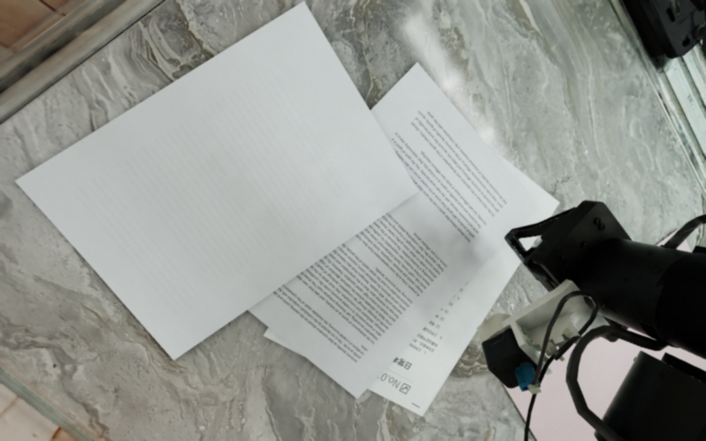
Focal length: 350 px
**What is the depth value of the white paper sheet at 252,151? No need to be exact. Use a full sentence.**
The camera is separated from the white paper sheet at 252,151 by 13in.

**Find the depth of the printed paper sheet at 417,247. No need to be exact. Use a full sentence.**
The camera sees the printed paper sheet at 417,247 at a depth of 15in.

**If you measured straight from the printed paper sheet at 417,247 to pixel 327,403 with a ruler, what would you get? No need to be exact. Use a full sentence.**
Taking depth into account, the printed paper sheet at 417,247 and pixel 327,403 are 8in apart.

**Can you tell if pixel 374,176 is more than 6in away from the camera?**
Yes.

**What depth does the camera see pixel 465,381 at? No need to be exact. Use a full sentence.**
The distance between the lens and pixel 465,381 is 16in.

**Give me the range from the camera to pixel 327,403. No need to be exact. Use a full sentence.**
The scene depth at pixel 327,403 is 15in.

